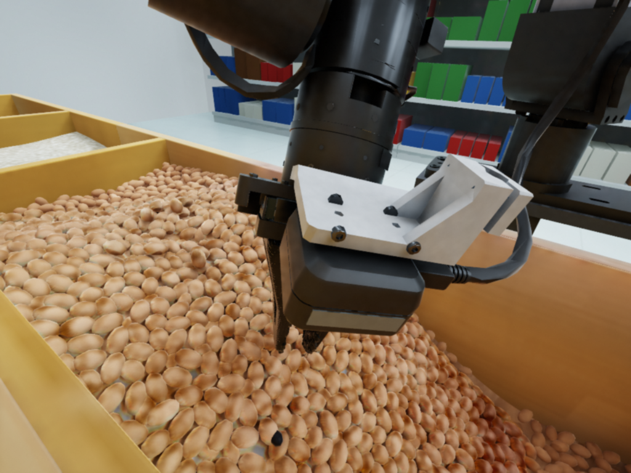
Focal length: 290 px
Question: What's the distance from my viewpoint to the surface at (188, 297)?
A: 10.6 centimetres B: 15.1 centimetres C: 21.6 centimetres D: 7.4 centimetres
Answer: C

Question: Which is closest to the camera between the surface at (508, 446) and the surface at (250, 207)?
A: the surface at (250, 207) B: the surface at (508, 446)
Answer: A

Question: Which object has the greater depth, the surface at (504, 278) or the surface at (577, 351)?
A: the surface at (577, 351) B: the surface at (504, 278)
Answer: A

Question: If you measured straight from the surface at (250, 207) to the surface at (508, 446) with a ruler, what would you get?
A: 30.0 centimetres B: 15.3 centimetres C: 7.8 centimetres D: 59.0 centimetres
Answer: A

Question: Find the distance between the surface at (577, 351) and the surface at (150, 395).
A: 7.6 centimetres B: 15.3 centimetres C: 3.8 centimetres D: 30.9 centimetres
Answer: D

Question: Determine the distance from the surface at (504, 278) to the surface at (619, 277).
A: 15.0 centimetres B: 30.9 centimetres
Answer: A

